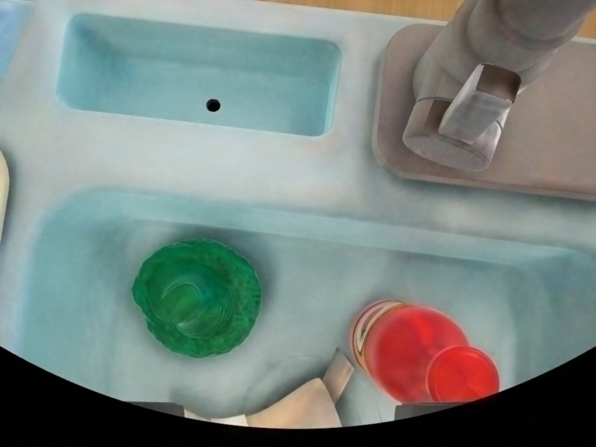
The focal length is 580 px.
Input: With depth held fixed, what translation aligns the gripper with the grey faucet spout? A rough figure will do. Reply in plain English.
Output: Move the gripper 4 cm to the right and 6 cm up.
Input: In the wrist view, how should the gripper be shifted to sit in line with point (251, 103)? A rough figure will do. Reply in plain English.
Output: That's 2 cm to the left and 3 cm up.
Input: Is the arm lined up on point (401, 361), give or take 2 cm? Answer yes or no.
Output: no
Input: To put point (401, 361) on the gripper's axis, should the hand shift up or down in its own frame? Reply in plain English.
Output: In the gripper frame, the vertical direction toward point (401, 361) is down.
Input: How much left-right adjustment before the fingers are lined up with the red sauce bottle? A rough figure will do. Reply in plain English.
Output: Close to 3 cm to the right.
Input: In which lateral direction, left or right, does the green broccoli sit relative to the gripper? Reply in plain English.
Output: Looks like left.
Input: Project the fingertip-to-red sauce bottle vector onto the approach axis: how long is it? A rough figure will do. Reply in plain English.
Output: Around 4 cm to go.
